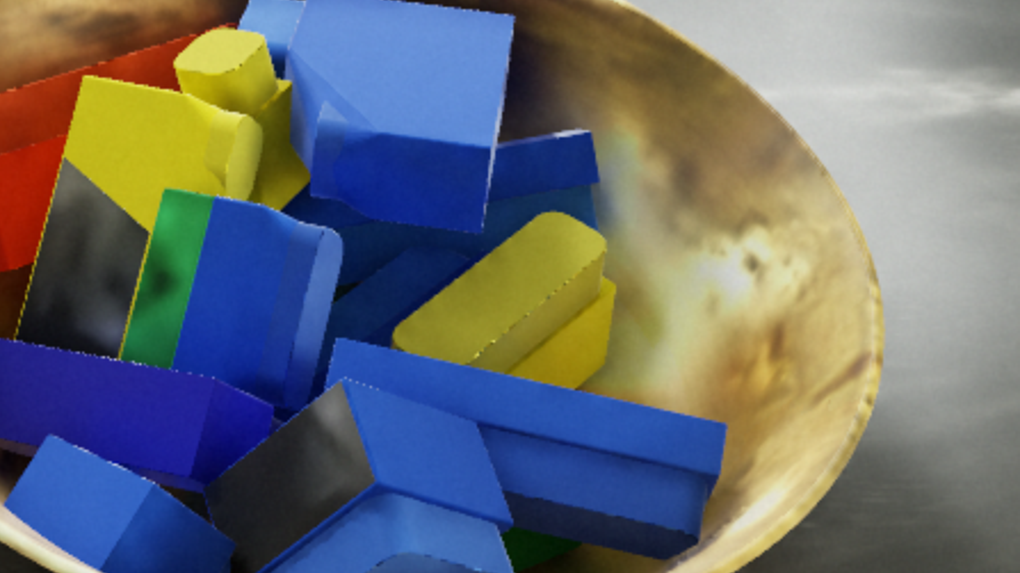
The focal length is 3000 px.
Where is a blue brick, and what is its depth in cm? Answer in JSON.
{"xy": [361, 523], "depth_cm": 87.8}
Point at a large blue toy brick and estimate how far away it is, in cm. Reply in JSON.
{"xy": [439, 87], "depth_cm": 102.9}
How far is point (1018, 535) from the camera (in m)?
1.03
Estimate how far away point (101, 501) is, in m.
0.90
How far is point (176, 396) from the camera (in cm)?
93.2
